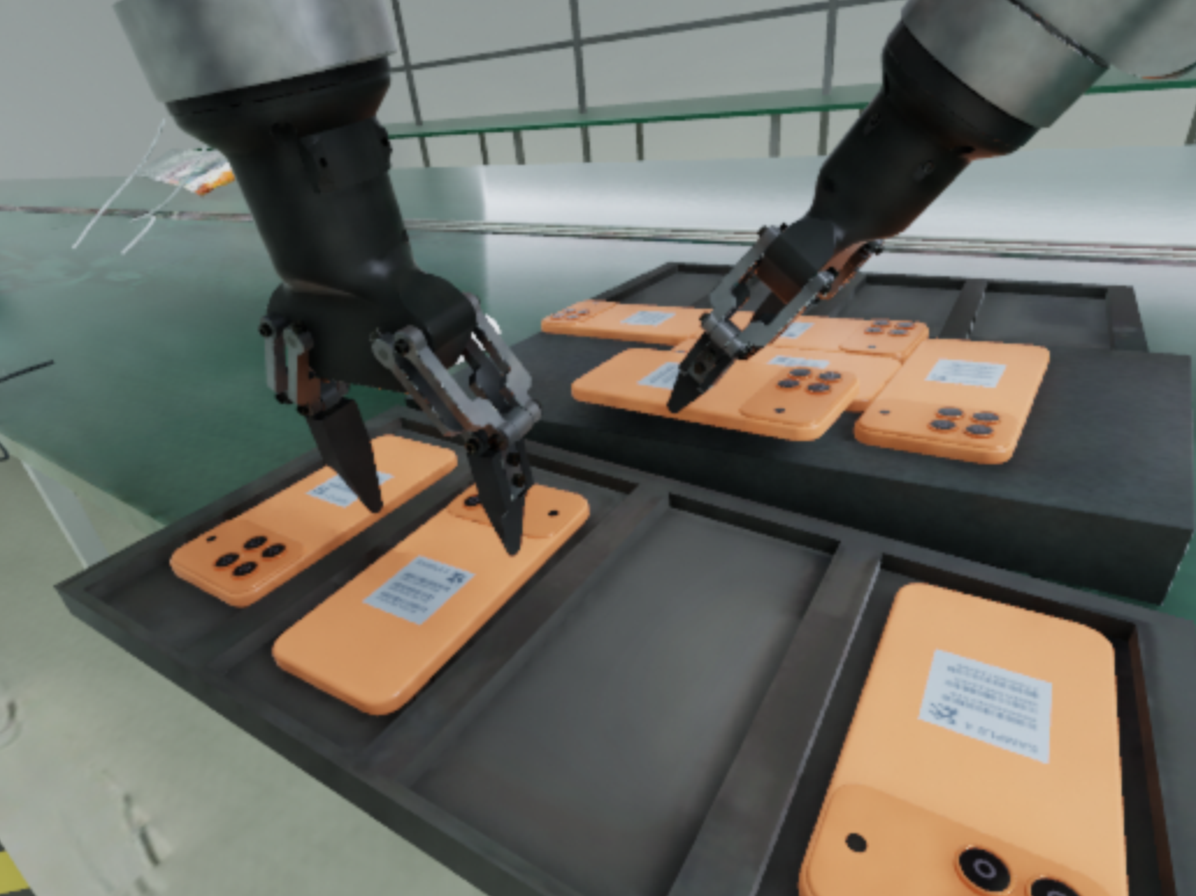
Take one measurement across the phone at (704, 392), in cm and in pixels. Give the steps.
Physical size ≈ 16.6 cm
Endpoints: (575, 378), (846, 408)
Size in the image = √((846 − 575)² + (408 − 378)²) = 273 px
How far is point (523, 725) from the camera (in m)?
0.259
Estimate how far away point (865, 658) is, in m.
0.273
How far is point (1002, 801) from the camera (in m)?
0.206
